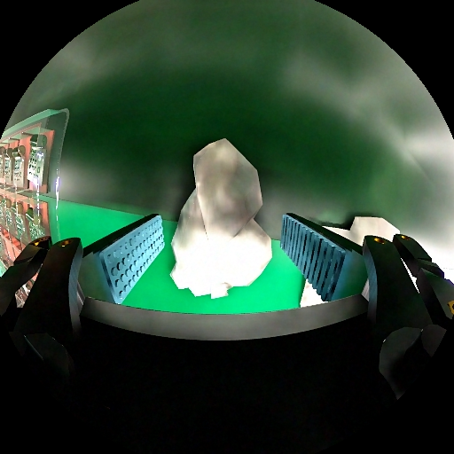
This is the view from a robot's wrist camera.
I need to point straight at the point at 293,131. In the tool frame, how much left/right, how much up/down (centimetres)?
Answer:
The gripper should go 5.7 cm right and 7.4 cm up.
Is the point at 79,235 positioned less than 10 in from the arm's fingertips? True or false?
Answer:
True
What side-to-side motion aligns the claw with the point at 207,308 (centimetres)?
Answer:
1.5 cm left, approximately.
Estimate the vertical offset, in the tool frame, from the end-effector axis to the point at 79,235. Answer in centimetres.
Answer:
The gripper's vertical error to the point at 79,235, expressed in its own frame, is 1.3 cm down.
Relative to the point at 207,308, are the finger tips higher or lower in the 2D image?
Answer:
In the 2D image, the finger tips appear higher than the point at 207,308.
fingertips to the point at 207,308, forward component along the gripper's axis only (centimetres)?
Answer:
Approximately 1.6 cm.
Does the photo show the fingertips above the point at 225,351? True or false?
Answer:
True.
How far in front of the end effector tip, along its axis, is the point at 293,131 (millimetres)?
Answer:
Around 18 mm to go.
